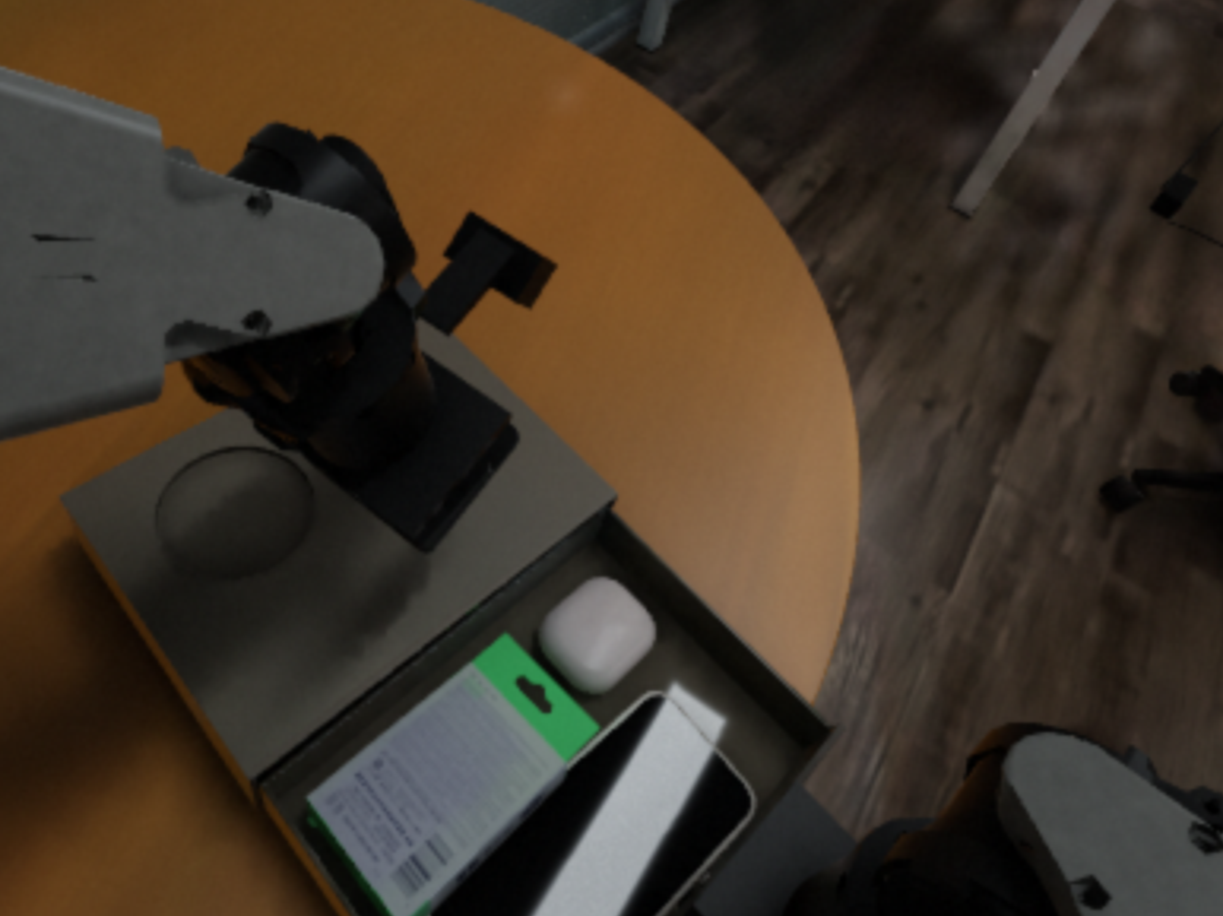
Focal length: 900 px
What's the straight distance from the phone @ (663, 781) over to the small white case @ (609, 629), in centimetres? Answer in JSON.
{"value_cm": 7.9}
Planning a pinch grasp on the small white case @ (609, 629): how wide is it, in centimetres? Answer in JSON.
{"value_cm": 5.8}
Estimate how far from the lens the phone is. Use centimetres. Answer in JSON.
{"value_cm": 45.5}
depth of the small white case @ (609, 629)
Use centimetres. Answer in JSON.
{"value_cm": 49.3}
